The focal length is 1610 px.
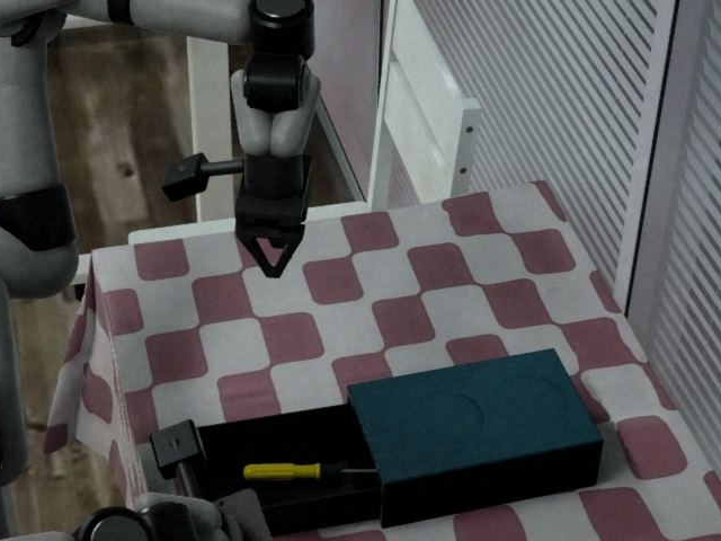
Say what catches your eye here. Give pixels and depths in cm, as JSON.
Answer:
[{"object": "white chair", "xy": [404, 30], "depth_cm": 234.9}, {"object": "yellow handled screwdriver", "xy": [288, 473], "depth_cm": 170.7}]

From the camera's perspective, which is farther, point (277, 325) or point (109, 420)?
point (109, 420)

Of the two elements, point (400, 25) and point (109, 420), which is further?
point (400, 25)

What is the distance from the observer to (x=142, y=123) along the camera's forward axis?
3560mm

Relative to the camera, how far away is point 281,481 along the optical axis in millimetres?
1717

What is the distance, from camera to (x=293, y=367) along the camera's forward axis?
1.861 meters

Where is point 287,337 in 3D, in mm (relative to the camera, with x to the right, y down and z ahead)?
(-86, 79, 1901)

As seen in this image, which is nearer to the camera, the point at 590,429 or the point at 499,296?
the point at 590,429

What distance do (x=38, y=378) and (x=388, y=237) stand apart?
1102 mm

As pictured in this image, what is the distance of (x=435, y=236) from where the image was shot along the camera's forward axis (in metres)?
2.056

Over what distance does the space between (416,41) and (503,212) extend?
0.341 m

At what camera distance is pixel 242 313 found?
1933mm

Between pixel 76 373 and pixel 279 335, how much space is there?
14.21 inches

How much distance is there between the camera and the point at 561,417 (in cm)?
171.2

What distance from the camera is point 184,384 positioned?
1836mm

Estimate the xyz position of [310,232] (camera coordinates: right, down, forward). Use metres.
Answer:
(-0.064, -0.048, 2.056)

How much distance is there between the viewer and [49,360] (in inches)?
116.92

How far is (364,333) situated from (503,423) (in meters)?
0.270
